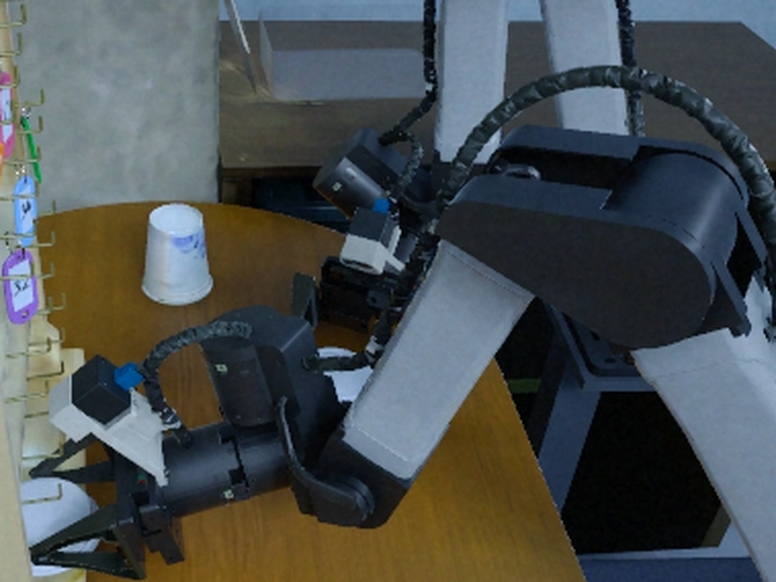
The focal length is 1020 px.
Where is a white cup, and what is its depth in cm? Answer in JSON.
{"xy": [187, 279], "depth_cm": 96.2}
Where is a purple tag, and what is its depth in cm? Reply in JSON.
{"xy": [27, 294], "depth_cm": 59.4}
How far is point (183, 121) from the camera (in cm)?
106.4
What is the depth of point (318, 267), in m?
1.031
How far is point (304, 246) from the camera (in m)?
1.059
